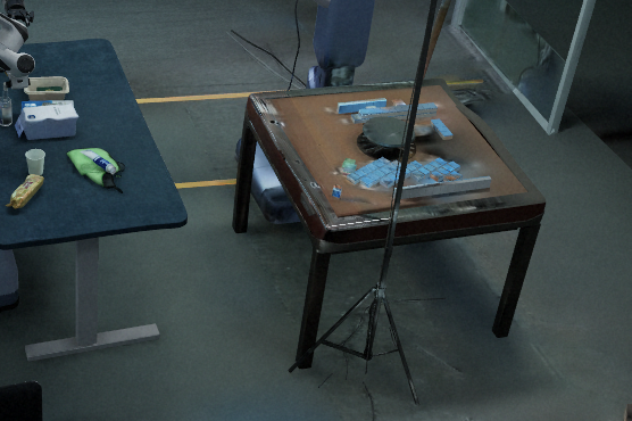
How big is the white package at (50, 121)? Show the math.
Actual size ≈ 26.0 cm
Endpoints: (14, 124), (77, 119)
Apparent size = sqrt((77 - 14)^2 + (124 - 119)^2) = 63 px
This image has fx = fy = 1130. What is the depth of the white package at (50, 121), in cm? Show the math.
Distance from the camera = focal length * actual size / apparent size = 1130 * 26.0 / 63 = 466.3 cm
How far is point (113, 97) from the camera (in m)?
4.865
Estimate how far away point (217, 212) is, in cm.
551.0
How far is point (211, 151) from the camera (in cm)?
593.5
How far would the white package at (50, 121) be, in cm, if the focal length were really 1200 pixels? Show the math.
Distance from the camera = focal length * actual size / apparent size = 1200 * 26.0 / 63 = 495.2 cm
